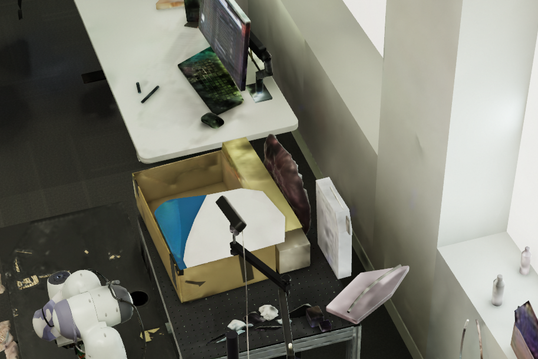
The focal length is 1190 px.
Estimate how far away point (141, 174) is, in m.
4.32
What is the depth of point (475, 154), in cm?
411.0
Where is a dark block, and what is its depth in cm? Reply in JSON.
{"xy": [314, 315], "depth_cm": 391.2}
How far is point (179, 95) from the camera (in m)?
5.07
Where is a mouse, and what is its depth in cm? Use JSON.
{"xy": [208, 118], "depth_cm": 490.1}
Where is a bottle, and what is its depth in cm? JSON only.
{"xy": [497, 286], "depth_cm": 405.9}
